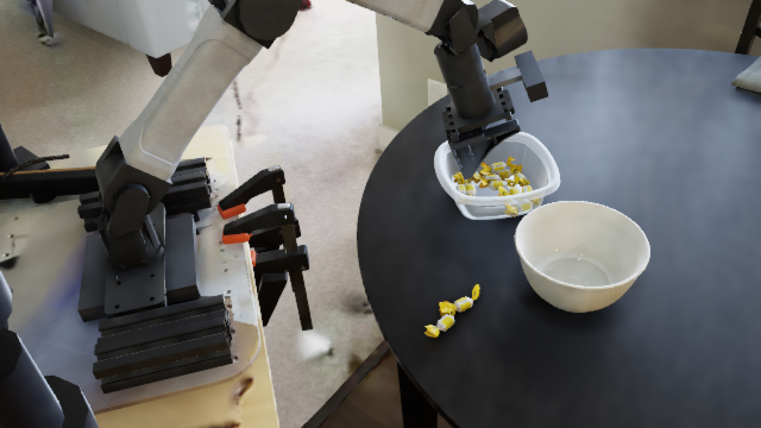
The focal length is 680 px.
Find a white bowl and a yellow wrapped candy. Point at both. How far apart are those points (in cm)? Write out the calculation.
White bowl: at (573, 269), depth ≈ 90.7 cm
Yellow wrapped candy: at (441, 323), depth ≈ 84.5 cm
Offset in the image plane ≈ 19.3 cm
Depth offset = 90.7 − 84.5 = 6.2 cm
Straight-line distance = √(offset in the image plane² + depth offset²) = √(19.3² + 6.2²) = 20.3 cm
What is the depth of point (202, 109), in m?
0.77
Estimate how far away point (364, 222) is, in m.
1.02
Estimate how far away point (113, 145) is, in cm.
78.8
